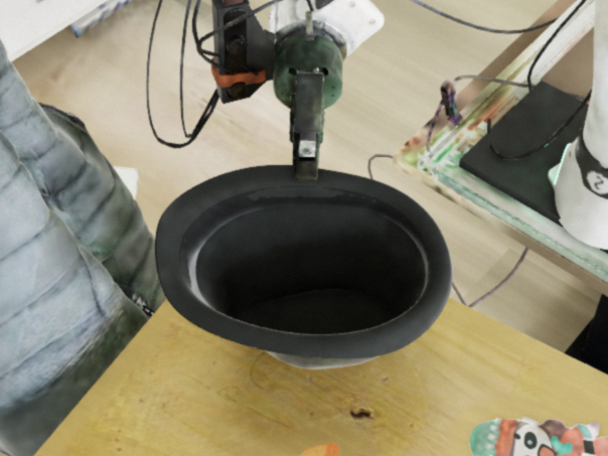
From the camera's point of view, is the black hat near (375, 268) or the point at (154, 78) farther away? Answer: point at (154, 78)
From the camera's point of view, is the point at (117, 164) or the point at (321, 214) farther away? Answer: point at (117, 164)
From the camera's point of view, is the point at (450, 374) or the point at (157, 168) farther away? Answer: point at (157, 168)
how far away is the point at (237, 347) from the camera in this shot
I need it in cm. A rough figure will do. Answer: 96
